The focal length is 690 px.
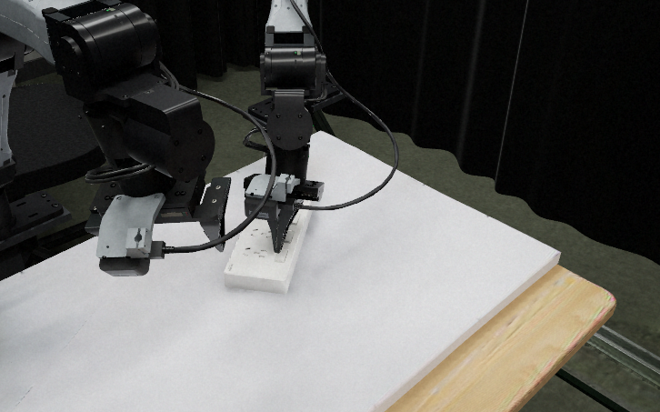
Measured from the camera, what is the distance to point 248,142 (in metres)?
0.90

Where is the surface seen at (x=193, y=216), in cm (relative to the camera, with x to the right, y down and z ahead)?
(-13.7, 1.1, 69.1)

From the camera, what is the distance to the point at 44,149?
1.59 meters

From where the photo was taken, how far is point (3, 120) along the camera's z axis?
2.864 feet

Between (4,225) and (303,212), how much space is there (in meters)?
0.44

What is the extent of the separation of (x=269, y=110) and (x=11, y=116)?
2.518 ft

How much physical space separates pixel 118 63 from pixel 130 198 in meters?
0.14

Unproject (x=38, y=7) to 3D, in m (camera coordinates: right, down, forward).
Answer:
(-0.256, -0.174, 0.608)

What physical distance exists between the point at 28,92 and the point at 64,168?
40.1 centimetres

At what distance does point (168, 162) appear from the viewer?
1.921 ft

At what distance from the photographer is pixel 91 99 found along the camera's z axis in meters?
0.60

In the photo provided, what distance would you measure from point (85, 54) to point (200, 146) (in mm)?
122

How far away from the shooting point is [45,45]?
0.61 metres

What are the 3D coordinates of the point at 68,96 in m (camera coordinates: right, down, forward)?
(-0.685, -0.286, 1.812)

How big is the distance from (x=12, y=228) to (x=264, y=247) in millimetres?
386

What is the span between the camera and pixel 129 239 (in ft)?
2.06

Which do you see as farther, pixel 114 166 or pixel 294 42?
pixel 294 42

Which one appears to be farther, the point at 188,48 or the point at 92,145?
the point at 188,48

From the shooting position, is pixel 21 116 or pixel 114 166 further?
pixel 21 116

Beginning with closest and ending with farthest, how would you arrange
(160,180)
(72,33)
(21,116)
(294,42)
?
(72,33)
(160,180)
(294,42)
(21,116)

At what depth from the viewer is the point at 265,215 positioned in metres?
0.87

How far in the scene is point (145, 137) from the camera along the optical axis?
1.943 ft

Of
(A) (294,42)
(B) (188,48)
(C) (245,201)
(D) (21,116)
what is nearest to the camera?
(C) (245,201)
